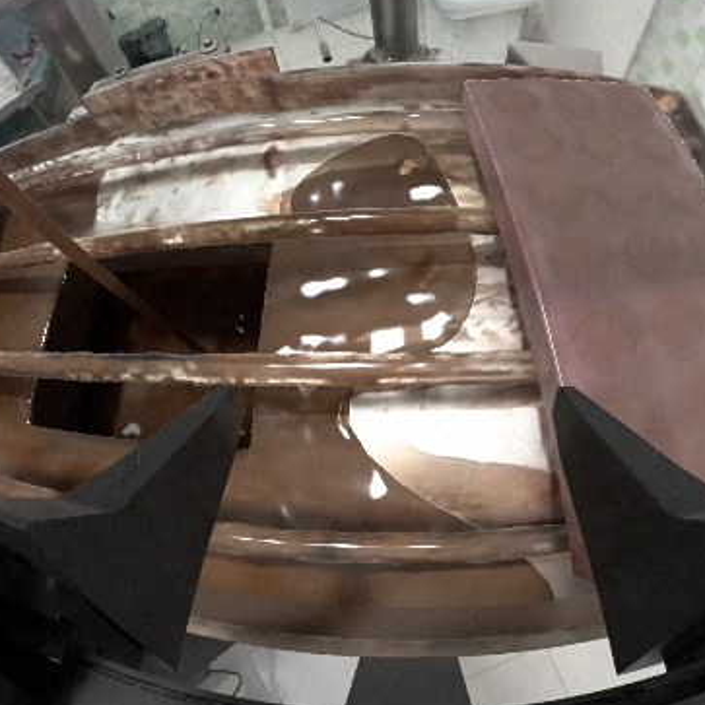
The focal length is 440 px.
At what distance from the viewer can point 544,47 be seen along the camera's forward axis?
0.264 meters

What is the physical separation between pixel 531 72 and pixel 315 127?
0.152m

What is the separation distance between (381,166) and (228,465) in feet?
0.759

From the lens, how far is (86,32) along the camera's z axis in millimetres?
308

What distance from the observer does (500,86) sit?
0.709 feet

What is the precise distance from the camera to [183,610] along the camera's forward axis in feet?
0.282

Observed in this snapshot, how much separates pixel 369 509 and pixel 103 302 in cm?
36.7

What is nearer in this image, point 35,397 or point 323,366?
point 323,366

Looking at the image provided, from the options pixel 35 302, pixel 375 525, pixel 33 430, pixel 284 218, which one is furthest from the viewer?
pixel 35 302

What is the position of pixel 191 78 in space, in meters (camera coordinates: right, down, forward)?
(-0.132, -0.208, 0.277)

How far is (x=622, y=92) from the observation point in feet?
0.677

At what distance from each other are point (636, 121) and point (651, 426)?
18.6 centimetres

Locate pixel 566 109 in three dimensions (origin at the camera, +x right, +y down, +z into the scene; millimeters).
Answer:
(122, -142, 205)

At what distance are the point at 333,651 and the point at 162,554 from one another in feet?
0.345

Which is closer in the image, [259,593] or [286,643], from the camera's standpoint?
[286,643]

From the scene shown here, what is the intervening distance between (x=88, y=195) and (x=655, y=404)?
0.425 meters

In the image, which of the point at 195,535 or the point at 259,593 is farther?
the point at 259,593

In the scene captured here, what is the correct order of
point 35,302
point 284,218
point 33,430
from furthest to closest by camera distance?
1. point 35,302
2. point 33,430
3. point 284,218

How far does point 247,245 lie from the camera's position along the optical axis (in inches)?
12.00

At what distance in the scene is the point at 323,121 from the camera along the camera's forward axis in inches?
10.11

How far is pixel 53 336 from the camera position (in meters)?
0.293

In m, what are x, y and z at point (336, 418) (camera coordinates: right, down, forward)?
(-0.009, 0.035, 0.232)

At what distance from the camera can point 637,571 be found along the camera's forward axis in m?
0.065
